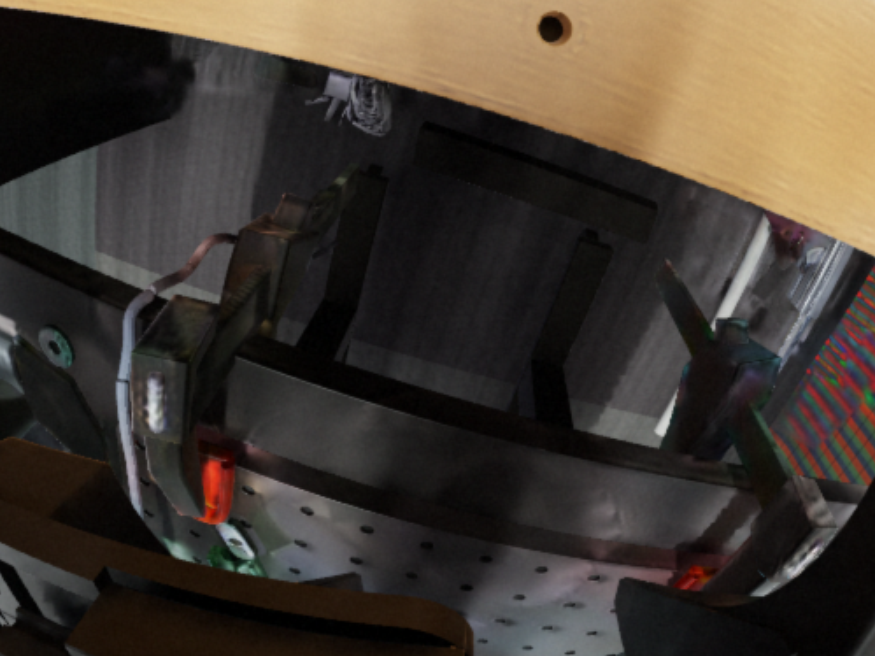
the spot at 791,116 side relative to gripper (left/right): Right
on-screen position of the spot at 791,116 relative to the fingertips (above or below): Above
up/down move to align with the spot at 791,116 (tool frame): 13.0 centimetres up
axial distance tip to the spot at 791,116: 2.9 centimetres
